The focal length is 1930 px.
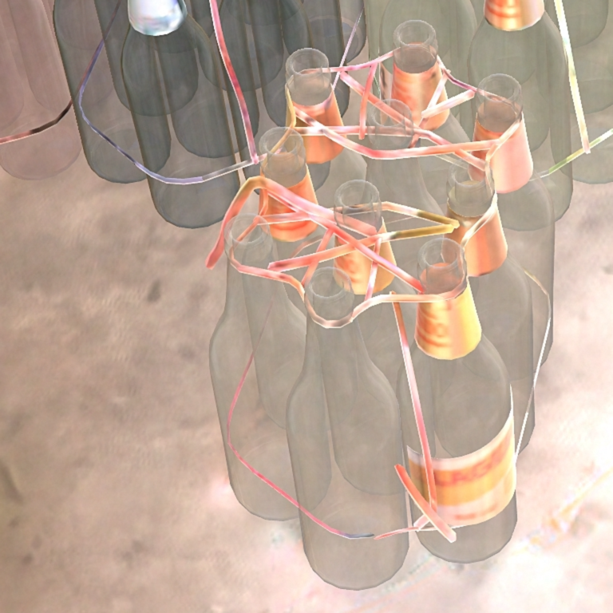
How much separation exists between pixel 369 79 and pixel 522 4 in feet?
0.464

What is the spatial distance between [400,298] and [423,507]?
0.532 feet

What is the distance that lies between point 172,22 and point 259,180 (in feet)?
0.690

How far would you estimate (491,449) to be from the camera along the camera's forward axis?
1.189 metres

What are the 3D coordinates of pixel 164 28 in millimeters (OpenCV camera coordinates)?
(-98, -191, 1327)

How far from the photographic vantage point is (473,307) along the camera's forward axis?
3.700ft

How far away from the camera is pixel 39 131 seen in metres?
1.475

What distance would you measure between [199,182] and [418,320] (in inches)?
13.68

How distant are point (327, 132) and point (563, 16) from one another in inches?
9.28

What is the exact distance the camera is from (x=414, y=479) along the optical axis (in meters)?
1.227

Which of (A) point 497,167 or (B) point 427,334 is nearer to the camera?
(B) point 427,334

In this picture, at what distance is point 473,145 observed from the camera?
1.170 m

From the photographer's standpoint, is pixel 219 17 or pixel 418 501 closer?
pixel 418 501

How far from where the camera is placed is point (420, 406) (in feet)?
3.810

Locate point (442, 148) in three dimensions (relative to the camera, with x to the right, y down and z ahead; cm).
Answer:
(8.3, -9.6, 117.0)

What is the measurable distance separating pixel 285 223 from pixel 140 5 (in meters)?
0.221

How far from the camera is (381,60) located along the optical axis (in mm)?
1222

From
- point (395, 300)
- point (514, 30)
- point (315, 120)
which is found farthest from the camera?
point (514, 30)

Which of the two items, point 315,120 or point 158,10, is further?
point 158,10

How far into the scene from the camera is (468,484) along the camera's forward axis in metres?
1.207

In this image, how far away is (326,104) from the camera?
121.3 cm

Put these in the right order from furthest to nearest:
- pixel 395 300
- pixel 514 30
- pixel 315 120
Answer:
pixel 514 30 → pixel 315 120 → pixel 395 300

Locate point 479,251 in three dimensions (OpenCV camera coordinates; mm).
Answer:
(104, -33, 1163)
